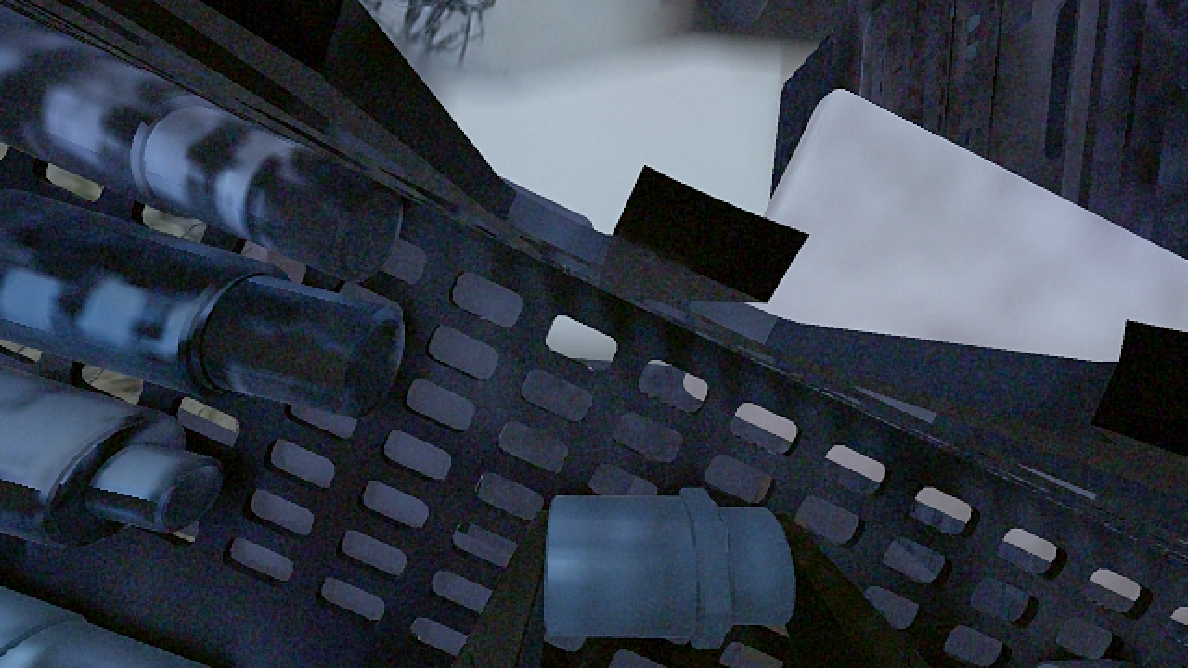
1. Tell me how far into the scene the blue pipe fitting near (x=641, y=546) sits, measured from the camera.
9.7 cm
